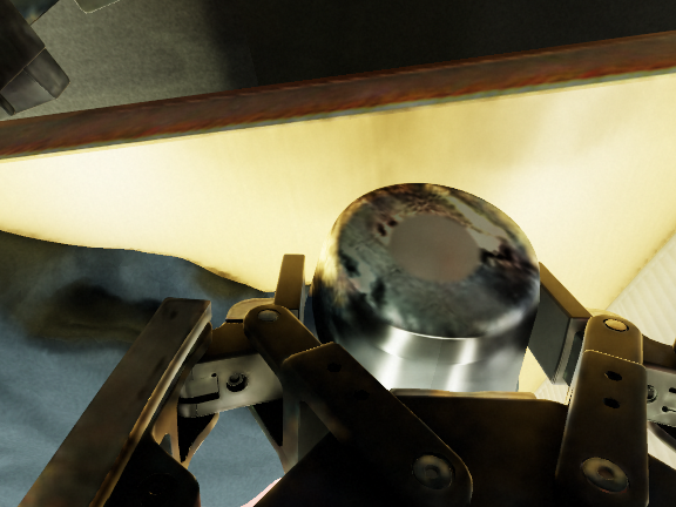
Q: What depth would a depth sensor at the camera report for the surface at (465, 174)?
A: 8.3 inches
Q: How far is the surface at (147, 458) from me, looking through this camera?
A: 3.0 inches
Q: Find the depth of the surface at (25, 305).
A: 8.1 inches
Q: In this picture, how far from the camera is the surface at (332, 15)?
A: 34.0 inches
